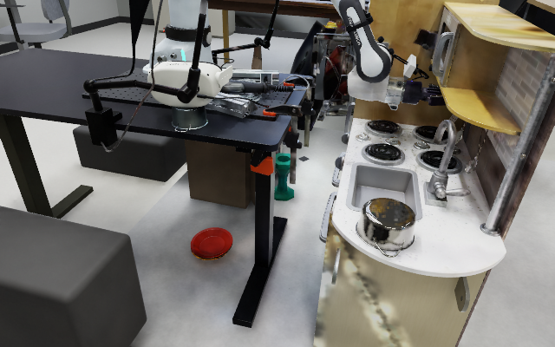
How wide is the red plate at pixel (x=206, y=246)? 175 mm
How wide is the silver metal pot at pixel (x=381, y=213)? 137 mm
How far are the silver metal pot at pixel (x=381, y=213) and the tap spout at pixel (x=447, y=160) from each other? 254 mm
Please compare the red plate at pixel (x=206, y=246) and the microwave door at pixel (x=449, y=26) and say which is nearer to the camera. the microwave door
